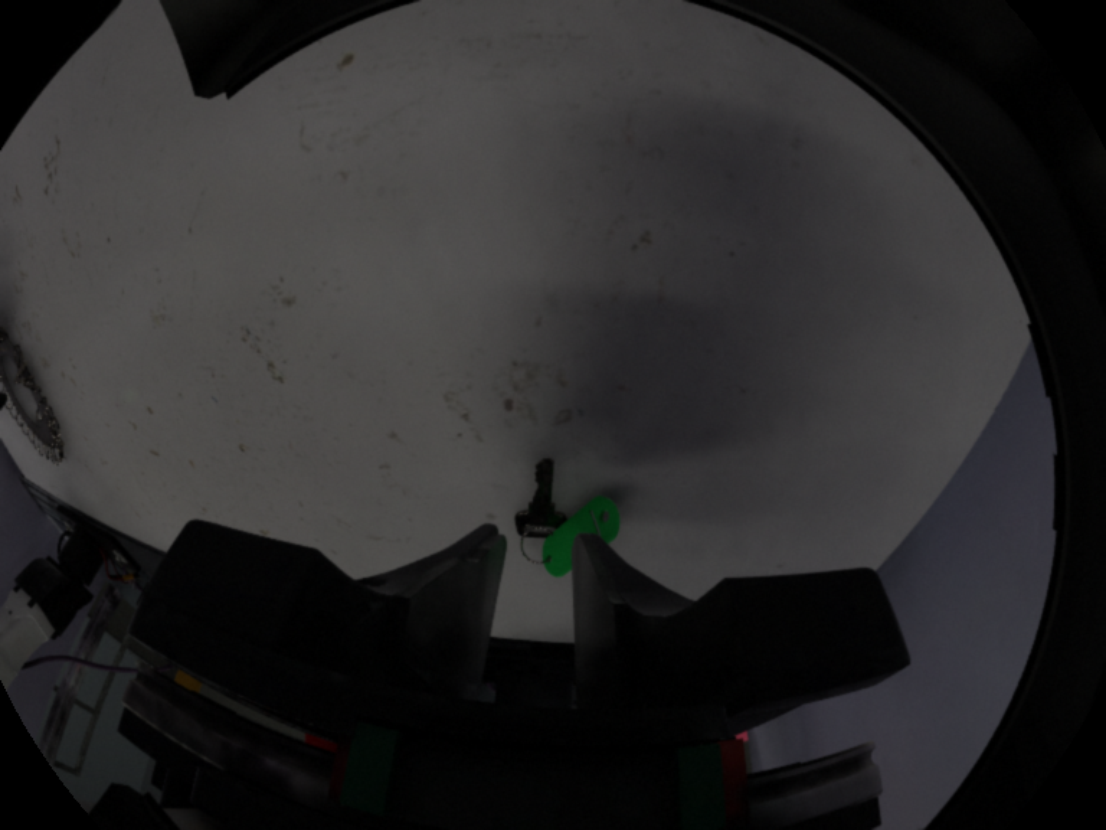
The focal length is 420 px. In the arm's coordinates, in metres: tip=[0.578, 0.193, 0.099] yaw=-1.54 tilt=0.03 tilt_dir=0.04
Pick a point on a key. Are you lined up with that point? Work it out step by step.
Key: at (543, 505)
Where the gripper would land: (545, 455)
Error right in the image ≈ 0.000 m
Error up in the image ≈ -0.029 m
Image right, in the arm's axes = (cos(yaw), sin(yaw)) = (cos(-1.54), sin(-1.54)) = (0.031, -1.000)
Image up, in the arm's axes = (-sin(yaw), cos(yaw)) = (1.000, 0.031)
Move = error right * image right + error up * image up = 0.000 * (0.031, -1.000) + (-0.029) * (1.000, 0.031) = (-0.029, -0.001) m
Goal = tip + move = (0.578, 0.193) + (-0.029, -0.001) = (0.549, 0.192) m
Length of the move = sqrt((-0.029)^2 + (-0.001)^2) = 0.029 m
Lined up (within 0.02 m)? 0.029 >= 0.02, so no
